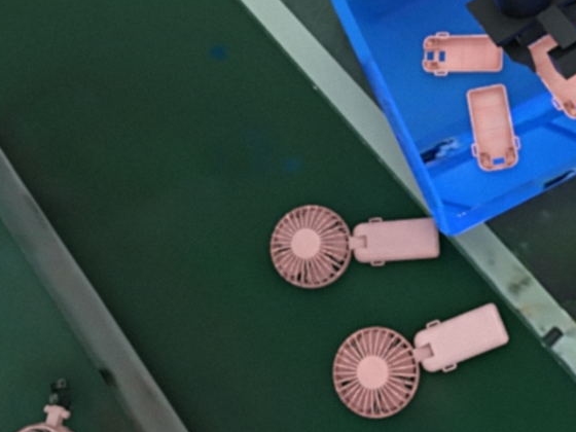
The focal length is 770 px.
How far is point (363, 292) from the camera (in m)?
0.850
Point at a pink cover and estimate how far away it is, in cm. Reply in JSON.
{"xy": [463, 50], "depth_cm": 87.6}
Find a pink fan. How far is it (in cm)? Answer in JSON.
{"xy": [386, 239], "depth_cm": 83.7}
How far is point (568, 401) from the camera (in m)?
0.777
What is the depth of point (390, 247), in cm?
83.4
